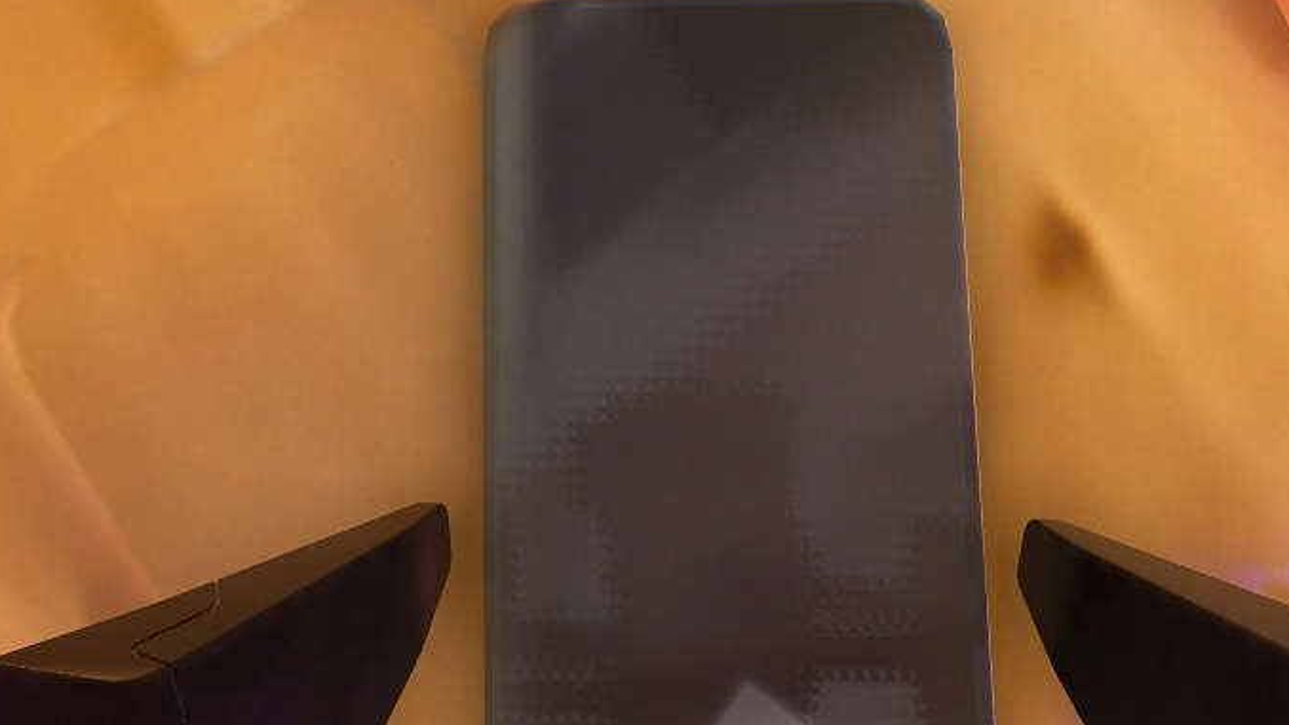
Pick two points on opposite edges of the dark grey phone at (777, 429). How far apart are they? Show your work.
True span ≈ 7.4 cm
Endpoints: (483, 432), (977, 428)
Span in pixels = √((977 − 483)² + (432 − 428)²) = 494 px
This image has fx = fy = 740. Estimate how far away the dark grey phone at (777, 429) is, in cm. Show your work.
Depth = focal length × true span ÷ span in pixels = 740 × 7.4 ÷ 494 = 11.1 cm
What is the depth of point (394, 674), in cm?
9.2
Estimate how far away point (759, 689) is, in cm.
10.8
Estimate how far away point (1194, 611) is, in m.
0.07
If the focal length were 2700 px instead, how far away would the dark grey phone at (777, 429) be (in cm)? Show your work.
Depth = focal length × true span ÷ span in pixels = 2700 × 7.4 ÷ 494 = 40.4 cm
